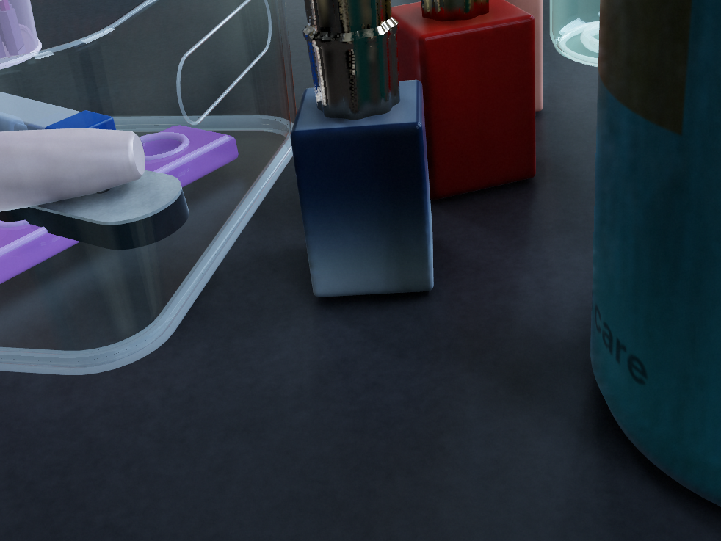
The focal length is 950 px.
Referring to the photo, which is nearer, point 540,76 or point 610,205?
point 610,205

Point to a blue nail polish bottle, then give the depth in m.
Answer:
(387, 218), 0.192 m

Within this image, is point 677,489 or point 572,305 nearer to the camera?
point 677,489

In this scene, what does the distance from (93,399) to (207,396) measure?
0.073ft

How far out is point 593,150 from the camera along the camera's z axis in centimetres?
25.5

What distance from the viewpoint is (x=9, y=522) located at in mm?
155

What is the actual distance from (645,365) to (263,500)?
0.063 meters

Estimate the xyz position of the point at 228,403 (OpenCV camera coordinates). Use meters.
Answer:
(-0.024, 0.025, 0.176)

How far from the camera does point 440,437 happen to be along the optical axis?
0.532 ft

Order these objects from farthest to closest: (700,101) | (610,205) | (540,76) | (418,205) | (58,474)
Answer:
(540,76)
(418,205)
(58,474)
(610,205)
(700,101)

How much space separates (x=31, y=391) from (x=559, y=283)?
0.357 ft

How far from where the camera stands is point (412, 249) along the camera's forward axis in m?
0.195

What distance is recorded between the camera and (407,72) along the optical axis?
0.754 feet

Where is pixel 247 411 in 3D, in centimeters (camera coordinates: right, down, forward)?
(-2.1, 2.6, 17.4)

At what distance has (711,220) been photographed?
11.8cm

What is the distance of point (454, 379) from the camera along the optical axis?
17.5 cm

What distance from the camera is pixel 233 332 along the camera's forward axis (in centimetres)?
19.6

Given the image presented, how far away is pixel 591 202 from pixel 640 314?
3.83 inches
